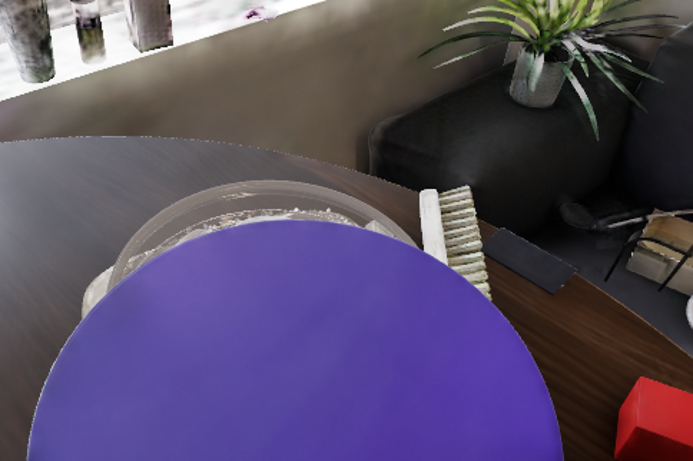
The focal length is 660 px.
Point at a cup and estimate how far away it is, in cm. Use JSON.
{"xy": [23, 5], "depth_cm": 79.8}
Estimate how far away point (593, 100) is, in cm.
136.6
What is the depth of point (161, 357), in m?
0.123
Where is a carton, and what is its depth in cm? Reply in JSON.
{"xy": [155, 27], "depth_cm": 93.7}
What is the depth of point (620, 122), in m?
1.370
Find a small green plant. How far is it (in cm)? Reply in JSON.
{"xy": [533, 86], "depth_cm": 114.7}
